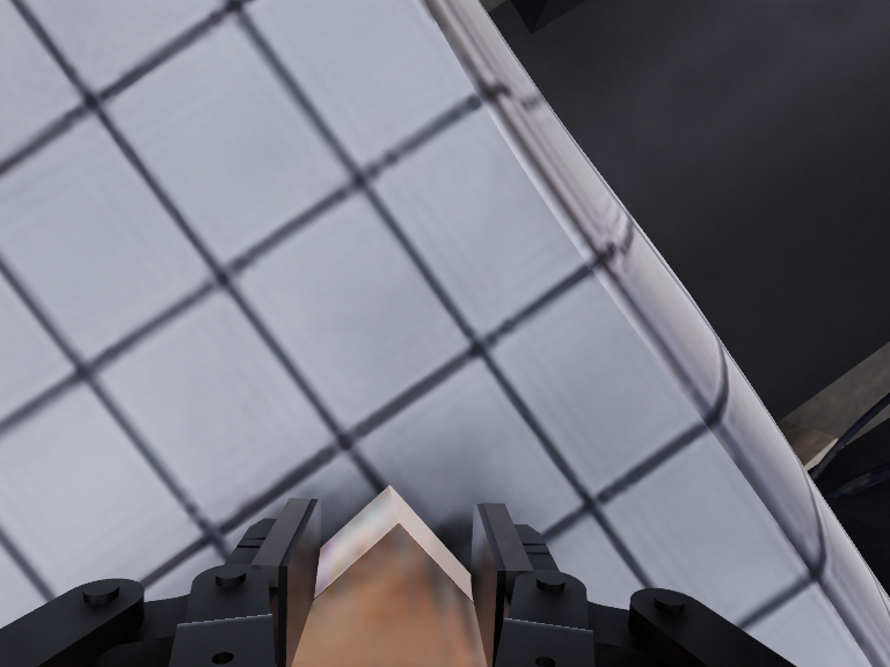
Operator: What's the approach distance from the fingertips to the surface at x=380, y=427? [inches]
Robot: 0.5 inches.
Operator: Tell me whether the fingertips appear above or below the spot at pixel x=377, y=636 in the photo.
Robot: Above.
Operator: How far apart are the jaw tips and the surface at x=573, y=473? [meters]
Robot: 0.047 meters.
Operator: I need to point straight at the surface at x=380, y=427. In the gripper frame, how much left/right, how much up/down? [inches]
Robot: Left: 0.2 inches, up: 1.0 inches.
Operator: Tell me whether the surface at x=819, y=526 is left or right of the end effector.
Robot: Right.
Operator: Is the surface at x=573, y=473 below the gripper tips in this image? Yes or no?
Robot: No.
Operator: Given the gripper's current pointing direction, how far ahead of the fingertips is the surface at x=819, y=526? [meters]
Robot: 0.025 meters.
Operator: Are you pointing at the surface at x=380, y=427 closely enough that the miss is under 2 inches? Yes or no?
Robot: Yes.
